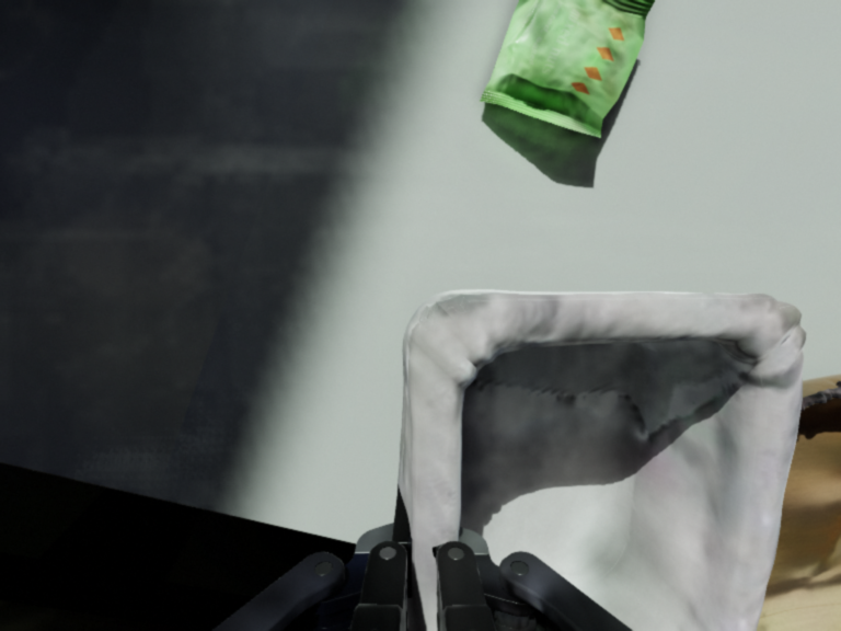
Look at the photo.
- By how much should the gripper move forward to bring its tips level with the green snack packet, in cm?
- ~12.3 cm
- What translation, sideways and vertical only, points the jaws at the green snack packet, in cm?
- right 8.6 cm / up 21.2 cm
